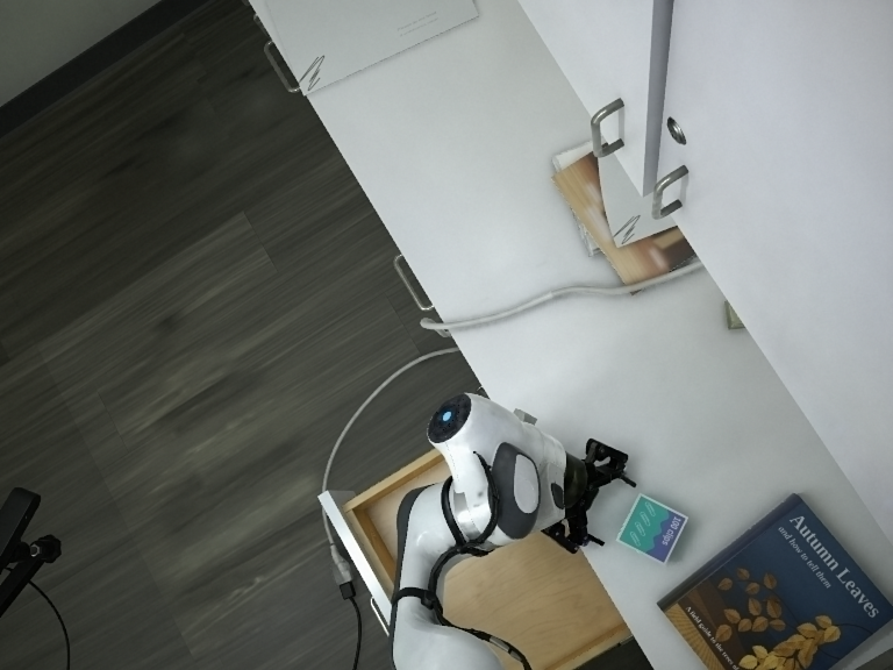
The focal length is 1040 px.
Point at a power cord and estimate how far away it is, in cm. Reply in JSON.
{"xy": [557, 292], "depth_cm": 150.5}
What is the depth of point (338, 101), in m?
1.628
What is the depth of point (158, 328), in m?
2.559
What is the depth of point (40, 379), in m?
2.591
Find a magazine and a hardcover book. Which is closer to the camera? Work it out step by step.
Magazine: pixel (588, 205), depth ~ 151.1 cm
Hardcover book: pixel (806, 599), depth ~ 136.3 cm
Compare the depths: 136.3 < 151.1
Closer to the camera: hardcover book
